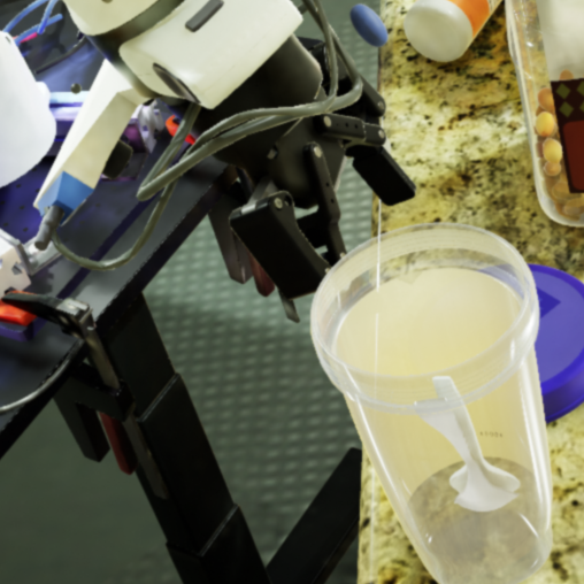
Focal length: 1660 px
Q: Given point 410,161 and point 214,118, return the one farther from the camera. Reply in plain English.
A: point 410,161
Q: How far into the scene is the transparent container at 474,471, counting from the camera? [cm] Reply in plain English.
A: That's 76.4 centimeters.
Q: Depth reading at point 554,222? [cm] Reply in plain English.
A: The camera is 104.4 centimeters from point 554,222.
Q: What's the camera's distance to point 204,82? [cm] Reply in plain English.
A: Close to 77.1 centimeters.
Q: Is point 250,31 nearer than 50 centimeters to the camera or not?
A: No.
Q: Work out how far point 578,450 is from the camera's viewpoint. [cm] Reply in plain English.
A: Point 578,450 sits about 90.6 centimeters away.
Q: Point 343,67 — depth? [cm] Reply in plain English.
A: Approximately 92.9 centimeters.
